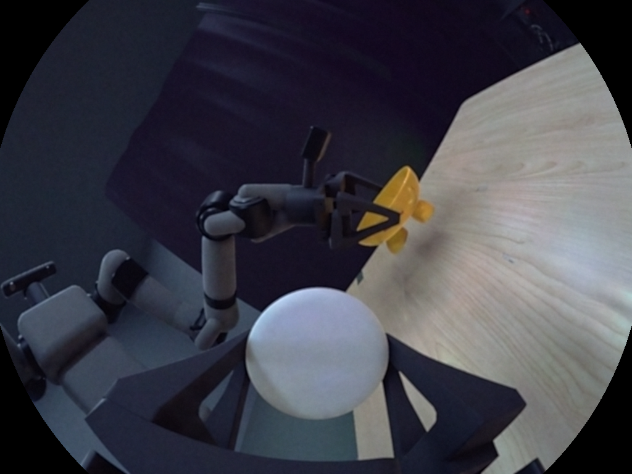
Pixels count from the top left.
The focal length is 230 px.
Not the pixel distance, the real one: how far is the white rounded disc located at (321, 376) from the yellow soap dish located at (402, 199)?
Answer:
About 22.0 cm.
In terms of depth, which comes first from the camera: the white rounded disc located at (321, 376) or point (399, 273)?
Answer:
The white rounded disc located at (321, 376).
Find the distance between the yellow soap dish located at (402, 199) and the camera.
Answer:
About 25.0 cm.
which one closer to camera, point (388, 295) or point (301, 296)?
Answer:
Point (301, 296).
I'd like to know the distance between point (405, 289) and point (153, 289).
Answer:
About 48.9 cm.
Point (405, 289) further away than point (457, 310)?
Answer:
Yes.
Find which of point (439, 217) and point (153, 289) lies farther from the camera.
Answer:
Point (153, 289).
